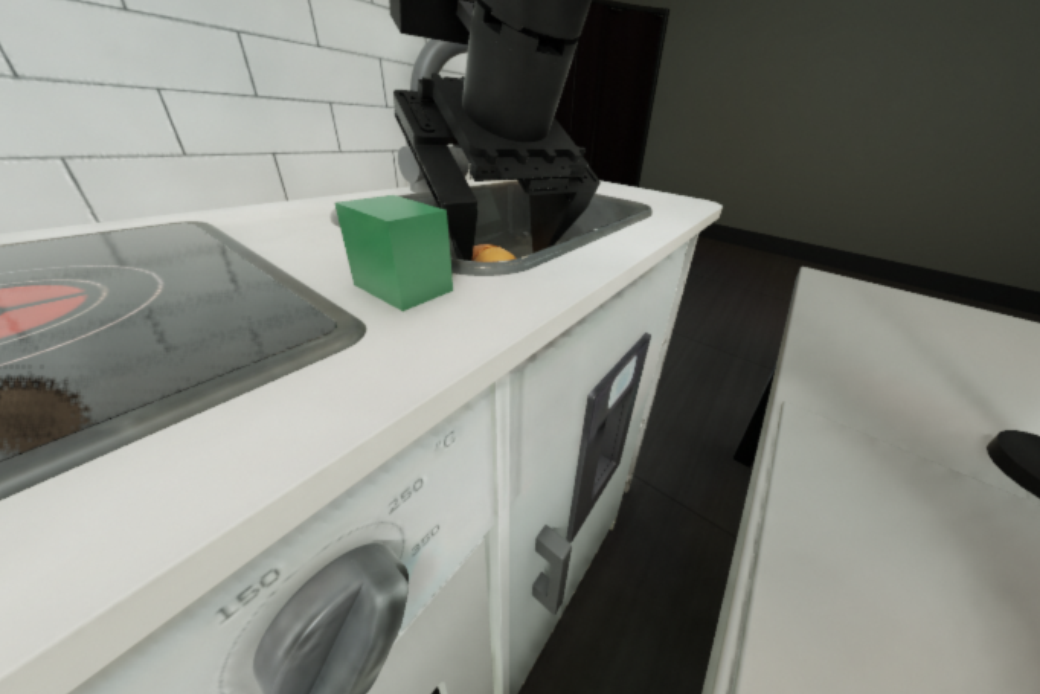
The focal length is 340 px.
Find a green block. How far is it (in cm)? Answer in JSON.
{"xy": [385, 255], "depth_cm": 13.6}
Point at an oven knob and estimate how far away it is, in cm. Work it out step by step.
Location: (324, 616)
Edge pixels: (295, 593), (377, 676)
Span in pixels = sqrt((377 - 295)^2 + (676 - 593)^2) = 117 px
True span ≈ 3.5 cm
Distance = focal length * true span / span in pixels = 340 * 3.5 / 117 = 10.2 cm
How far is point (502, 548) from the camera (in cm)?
20.8
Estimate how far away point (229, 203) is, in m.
0.254
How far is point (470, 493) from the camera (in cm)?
16.2
